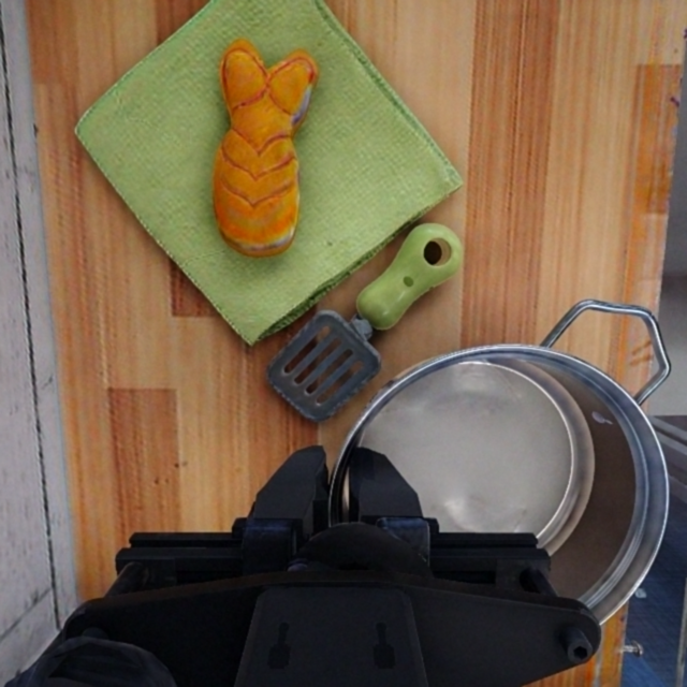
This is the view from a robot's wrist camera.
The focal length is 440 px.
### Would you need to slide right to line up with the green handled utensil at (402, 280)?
Yes.

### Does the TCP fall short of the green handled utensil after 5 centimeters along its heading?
No.

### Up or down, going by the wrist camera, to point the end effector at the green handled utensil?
Up.

